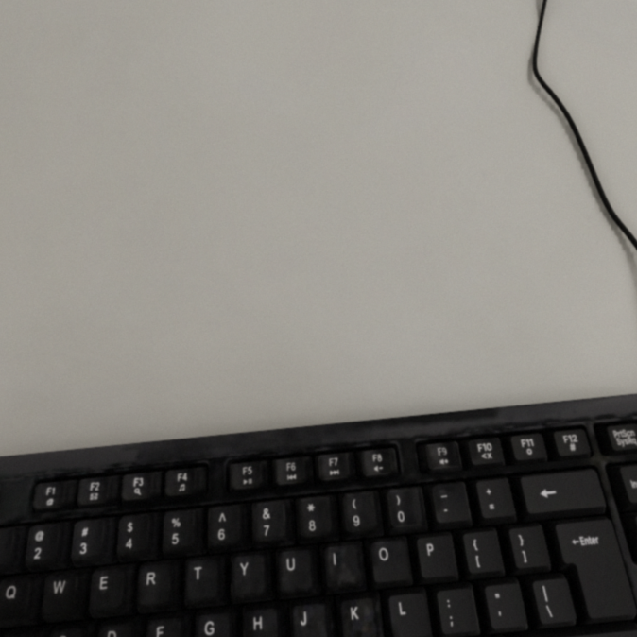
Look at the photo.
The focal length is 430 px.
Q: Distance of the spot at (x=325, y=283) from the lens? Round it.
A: Looks like 26 centimeters.
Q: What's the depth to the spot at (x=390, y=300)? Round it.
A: Roughly 25 centimeters from the viewpoint.
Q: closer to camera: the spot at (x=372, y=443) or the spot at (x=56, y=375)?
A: the spot at (x=372, y=443)
